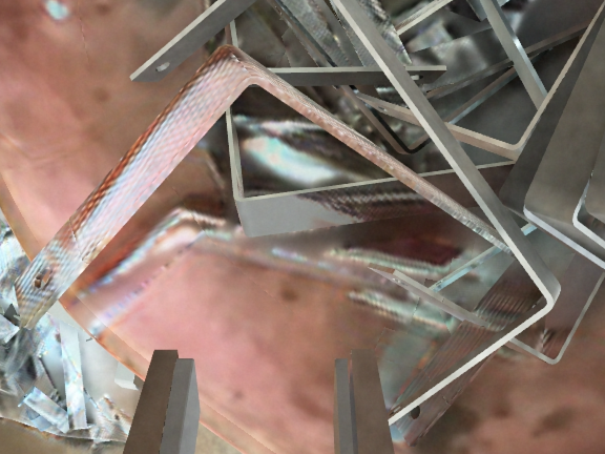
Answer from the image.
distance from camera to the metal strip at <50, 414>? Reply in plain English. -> It's 741 millimeters away.
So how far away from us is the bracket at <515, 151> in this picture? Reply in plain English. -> Close to 250 millimeters.
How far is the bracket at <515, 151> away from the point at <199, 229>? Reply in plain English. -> About 135 millimeters, straight-line.
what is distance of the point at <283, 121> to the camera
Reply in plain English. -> It's roughly 338 millimeters from the lens.
